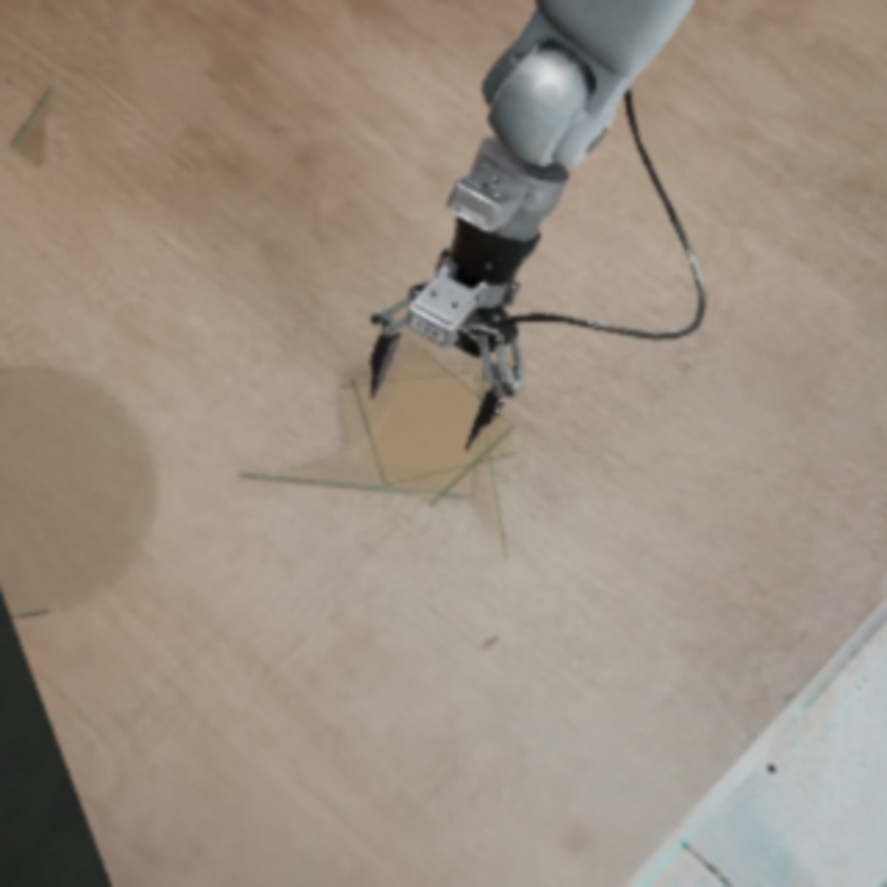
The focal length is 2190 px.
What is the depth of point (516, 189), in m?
1.67
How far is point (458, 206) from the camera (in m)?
1.66
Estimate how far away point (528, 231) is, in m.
1.72
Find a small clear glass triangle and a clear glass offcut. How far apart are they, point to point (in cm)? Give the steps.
Small clear glass triangle: at (34, 126), depth ≈ 197.5 cm
Clear glass offcut: at (433, 411), depth ≈ 185.7 cm
Difference across the image ≈ 44.6 cm
Depth difference = 197.5 - 185.7 = 11.8 cm
Total distance = √(difference across the image² + depth difference²) = √(44.6² + 11.8²) = 46.1 cm
